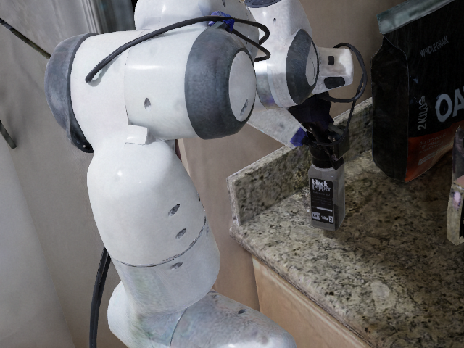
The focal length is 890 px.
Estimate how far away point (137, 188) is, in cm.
84.2
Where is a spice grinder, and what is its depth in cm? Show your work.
Pixel: (324, 184)
Endpoints: (309, 196), (345, 195)
Size in the image = sqrt((345 - 309)**2 + (196 - 195)**2) = 36 px
Real size ~ 6.5 cm
Depth = focal length * real size / size in the image = 890 * 6.5 / 36 = 160.7 cm
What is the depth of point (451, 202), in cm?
145.8
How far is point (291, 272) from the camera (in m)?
1.563
